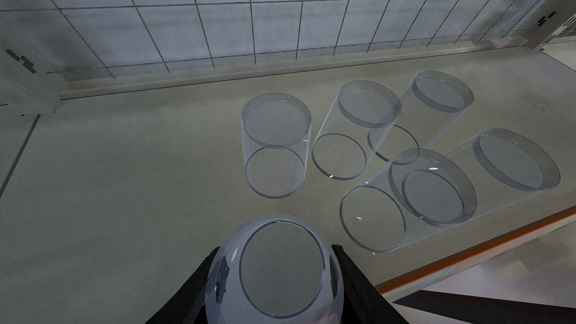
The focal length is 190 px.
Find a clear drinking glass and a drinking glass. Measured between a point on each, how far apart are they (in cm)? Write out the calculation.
Clear drinking glass: pixel (407, 209), depth ≈ 11.0 cm
Drinking glass: pixel (265, 115), depth ≈ 14.5 cm
Gap in the image plane ≈ 11.0 cm
Depth gap = 14.5 - 11.0 = 3.5 cm
Total distance = √(gap in the image plane² + depth gap²) = √(11.0² + 3.5²) = 11.5 cm
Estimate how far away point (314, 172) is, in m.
0.21
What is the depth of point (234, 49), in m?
0.30
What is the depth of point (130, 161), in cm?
20.2
